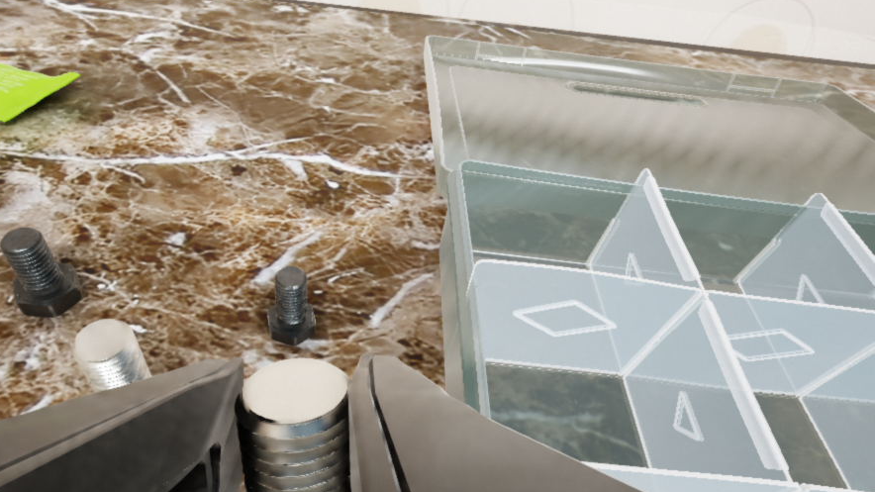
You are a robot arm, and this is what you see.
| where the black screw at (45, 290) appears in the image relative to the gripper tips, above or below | above |
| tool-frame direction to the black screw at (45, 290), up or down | down |
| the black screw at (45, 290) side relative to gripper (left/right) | left |
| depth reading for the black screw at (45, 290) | 0.200m |
